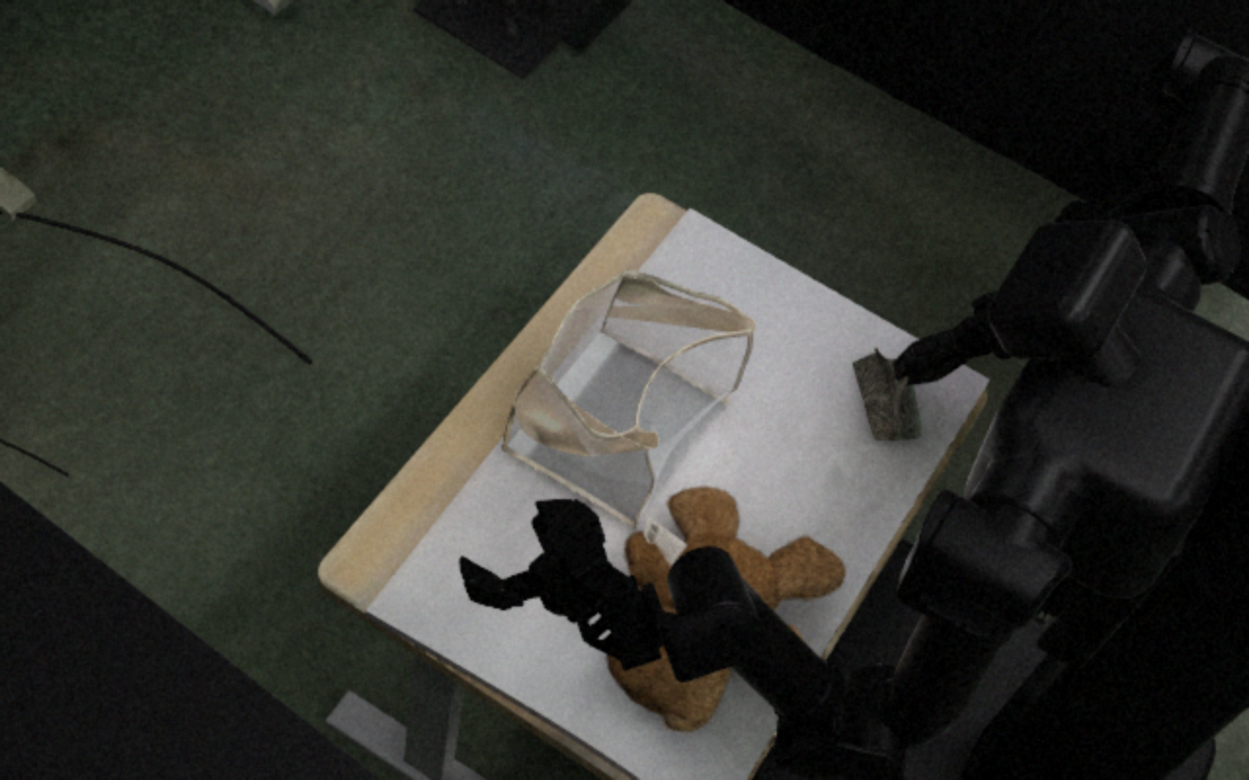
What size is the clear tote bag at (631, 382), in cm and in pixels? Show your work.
Physical size ≈ 30.9 cm
Endpoints: (563, 485), (693, 290)
Apparent size = sqrt((693 - 563)^2 + (485 - 290)^2) = 234 px
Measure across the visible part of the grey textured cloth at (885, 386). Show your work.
Physical size ≈ 13.6 cm
Endpoints: (874, 347), (901, 440)
Apparent size = sqrt((901 - 874)^2 + (440 - 347)^2) = 97 px
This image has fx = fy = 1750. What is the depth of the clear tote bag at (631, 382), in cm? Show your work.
Depth = focal length * physical size / apparent size = 1750 * 30.9 / 234 = 231.1 cm
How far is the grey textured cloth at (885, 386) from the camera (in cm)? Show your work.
Depth = focal length * physical size / apparent size = 1750 * 13.6 / 97 = 245.4 cm
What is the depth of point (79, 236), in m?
3.18
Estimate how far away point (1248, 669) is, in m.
1.88
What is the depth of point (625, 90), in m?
3.55
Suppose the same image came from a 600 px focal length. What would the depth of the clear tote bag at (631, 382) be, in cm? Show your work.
Depth = focal length * physical size / apparent size = 600 * 30.9 / 234 = 79.2 cm
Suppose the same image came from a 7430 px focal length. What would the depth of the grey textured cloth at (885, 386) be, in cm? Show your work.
Depth = focal length * physical size / apparent size = 7430 * 13.6 / 97 = 1041.7 cm
